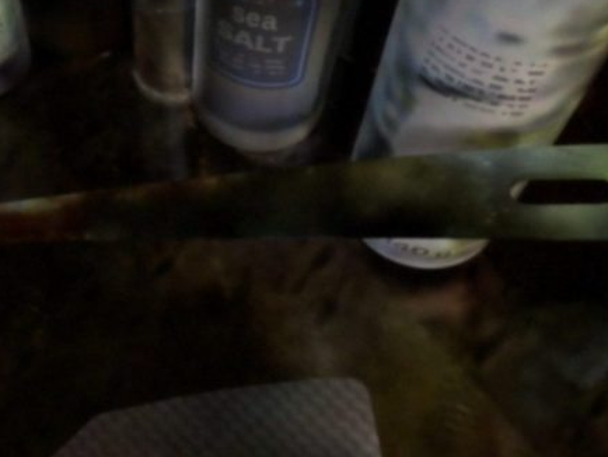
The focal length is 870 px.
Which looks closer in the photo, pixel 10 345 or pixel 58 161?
pixel 10 345

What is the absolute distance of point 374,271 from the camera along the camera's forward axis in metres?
0.29

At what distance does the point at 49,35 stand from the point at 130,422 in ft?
0.59

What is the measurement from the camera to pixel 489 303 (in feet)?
0.96

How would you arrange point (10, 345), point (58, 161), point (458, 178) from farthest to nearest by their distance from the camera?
point (58, 161) > point (10, 345) > point (458, 178)

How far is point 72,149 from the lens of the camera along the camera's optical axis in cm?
30.4

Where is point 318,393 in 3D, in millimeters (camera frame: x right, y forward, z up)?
(3, 195, -37)

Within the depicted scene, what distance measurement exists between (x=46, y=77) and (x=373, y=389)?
0.17m

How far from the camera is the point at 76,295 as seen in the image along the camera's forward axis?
0.907ft

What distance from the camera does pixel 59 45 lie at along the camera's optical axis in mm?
317

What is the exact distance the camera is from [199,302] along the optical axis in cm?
28.1

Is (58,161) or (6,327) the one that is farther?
(58,161)

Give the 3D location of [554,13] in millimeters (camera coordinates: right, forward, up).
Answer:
(51, 193, 44)

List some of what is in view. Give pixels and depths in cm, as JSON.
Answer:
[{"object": "spice jar", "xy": [251, 66], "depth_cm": 27.0}]

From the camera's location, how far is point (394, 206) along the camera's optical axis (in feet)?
0.58

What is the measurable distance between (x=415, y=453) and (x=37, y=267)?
0.13 meters

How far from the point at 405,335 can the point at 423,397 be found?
0.02 metres

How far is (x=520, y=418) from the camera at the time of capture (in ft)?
0.90
